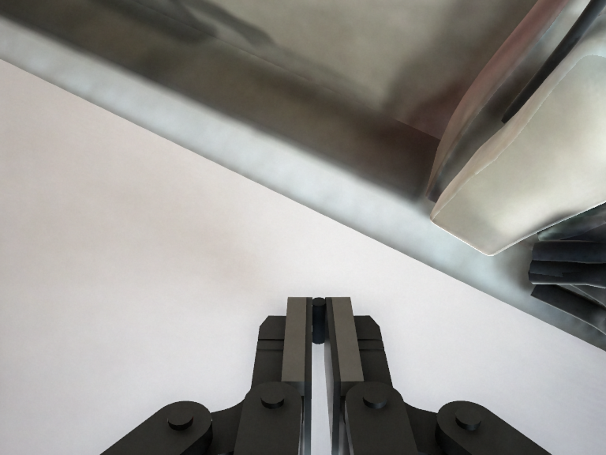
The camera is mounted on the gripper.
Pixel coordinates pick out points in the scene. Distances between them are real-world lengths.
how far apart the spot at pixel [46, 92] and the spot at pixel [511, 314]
17.7 centimeters
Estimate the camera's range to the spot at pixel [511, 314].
19.3 centimeters
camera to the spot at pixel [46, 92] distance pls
22.3 centimeters
